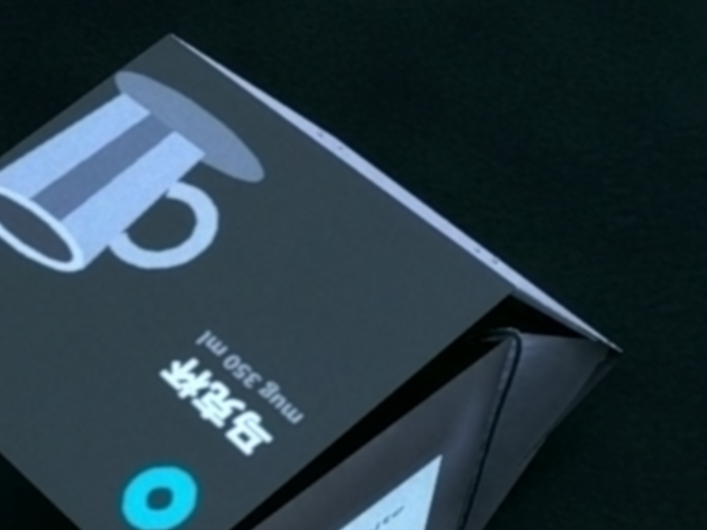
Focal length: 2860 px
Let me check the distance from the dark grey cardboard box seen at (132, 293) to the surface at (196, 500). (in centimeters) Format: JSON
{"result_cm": 5.3}
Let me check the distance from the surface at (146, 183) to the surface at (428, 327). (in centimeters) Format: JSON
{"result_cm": 7.2}
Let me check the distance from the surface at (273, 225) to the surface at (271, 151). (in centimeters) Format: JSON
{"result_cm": 2.0}
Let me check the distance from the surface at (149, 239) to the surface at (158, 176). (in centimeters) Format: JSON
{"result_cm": 1.7}
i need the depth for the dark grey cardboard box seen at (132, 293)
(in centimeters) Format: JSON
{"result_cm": 60.6}
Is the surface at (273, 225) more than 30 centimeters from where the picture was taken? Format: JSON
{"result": true}
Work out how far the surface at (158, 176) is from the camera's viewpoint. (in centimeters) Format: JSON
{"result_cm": 62.4}
